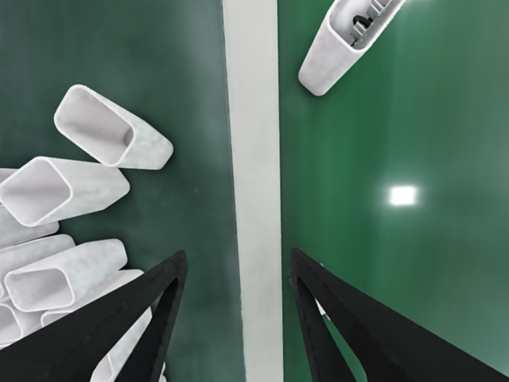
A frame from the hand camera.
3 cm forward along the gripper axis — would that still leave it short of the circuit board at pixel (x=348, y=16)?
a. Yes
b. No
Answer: a
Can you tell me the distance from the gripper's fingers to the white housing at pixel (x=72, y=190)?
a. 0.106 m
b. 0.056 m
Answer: a
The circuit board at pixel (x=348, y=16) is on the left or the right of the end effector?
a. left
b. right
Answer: b
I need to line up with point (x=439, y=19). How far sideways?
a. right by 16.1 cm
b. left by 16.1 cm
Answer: a
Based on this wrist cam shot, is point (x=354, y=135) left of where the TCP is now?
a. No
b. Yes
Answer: a
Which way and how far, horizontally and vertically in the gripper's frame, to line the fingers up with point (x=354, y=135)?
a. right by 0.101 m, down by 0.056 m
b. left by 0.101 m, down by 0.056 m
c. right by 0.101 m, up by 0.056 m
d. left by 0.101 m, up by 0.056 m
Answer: c
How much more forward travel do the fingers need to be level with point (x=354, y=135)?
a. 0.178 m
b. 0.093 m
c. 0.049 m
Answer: b
